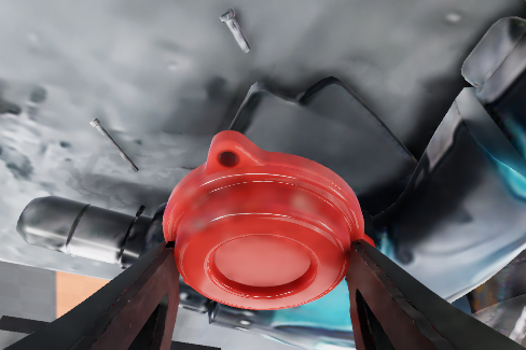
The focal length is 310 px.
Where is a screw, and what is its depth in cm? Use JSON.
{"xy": [229, 16], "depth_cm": 12.5}
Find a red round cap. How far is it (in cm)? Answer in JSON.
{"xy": [232, 243], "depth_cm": 8.5}
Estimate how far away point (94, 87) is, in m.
0.15
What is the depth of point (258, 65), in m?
0.14
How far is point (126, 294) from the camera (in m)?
0.06
